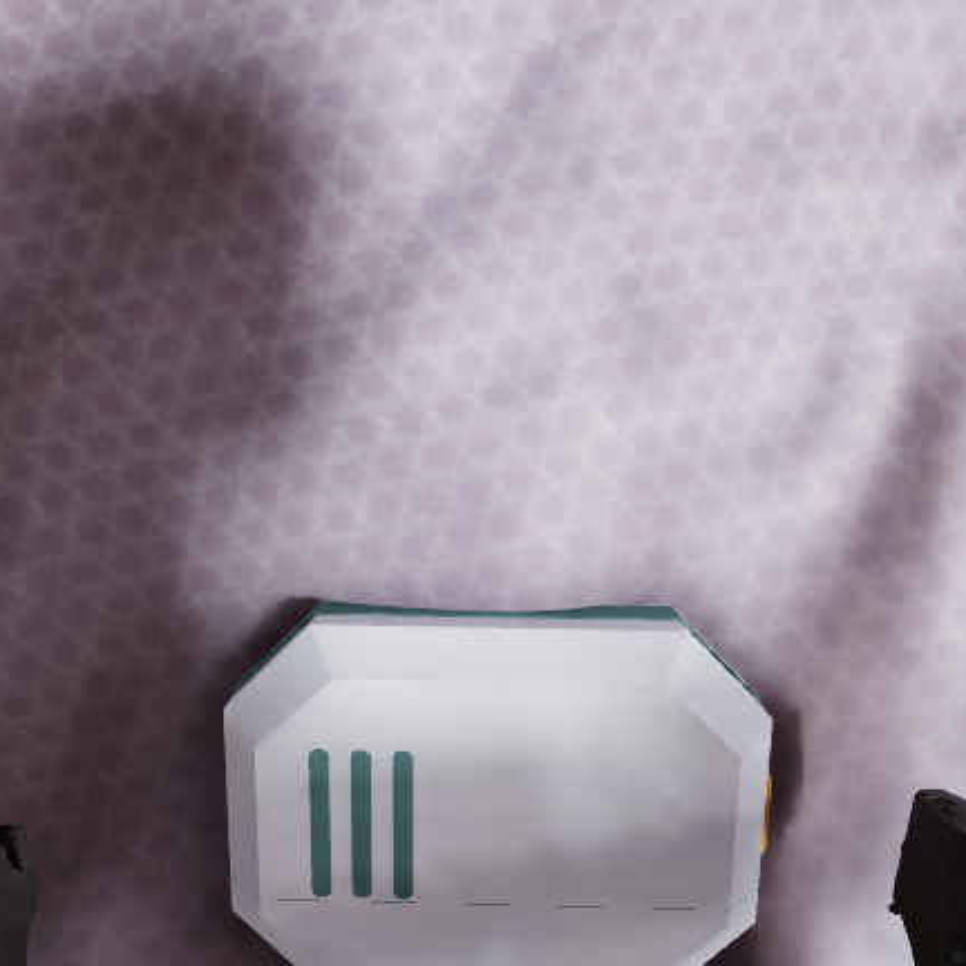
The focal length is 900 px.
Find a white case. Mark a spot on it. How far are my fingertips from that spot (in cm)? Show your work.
Where the fingertips would meet: at (464, 859), depth ≈ 9.3 cm
White case: at (562, 759), depth ≈ 9.6 cm
Ahead = object depth - fingertip depth = 9.6 - 9.3 = 0.3 cm
Right of the fingertips ≈ 1.0 cm
Down from the fingertips ≈ -1.0 cm
Straight-line distance = √(ahead² + right² + down²) = √(0.3² + 1.0² + (-1.0)²) = 1.4 cm
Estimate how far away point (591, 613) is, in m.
0.103
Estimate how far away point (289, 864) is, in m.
0.099
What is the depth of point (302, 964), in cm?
10.5
